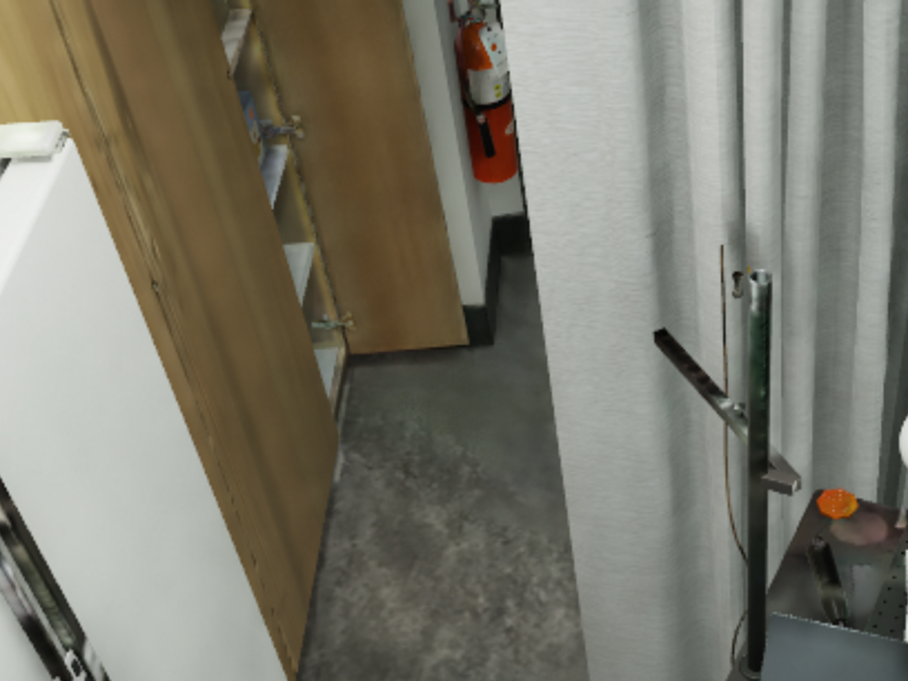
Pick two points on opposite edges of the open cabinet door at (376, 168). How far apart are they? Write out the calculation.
Actual size ≈ 32.6 cm
Edge pixels: (302, 184), (433, 157)
Size in the image = √((433 − 302)² + (184 − 157)²) = 134 px
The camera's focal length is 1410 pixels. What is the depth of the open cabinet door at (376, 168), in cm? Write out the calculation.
Depth = focal length × actual size ÷ size in the image = 1410 × 32.6 ÷ 134 = 343.0 cm
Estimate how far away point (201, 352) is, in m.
2.540
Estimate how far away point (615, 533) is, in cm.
263.0
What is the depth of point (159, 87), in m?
2.404
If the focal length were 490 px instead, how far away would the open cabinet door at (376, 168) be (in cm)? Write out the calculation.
Depth = focal length × actual size ÷ size in the image = 490 × 32.6 ÷ 134 = 119.2 cm
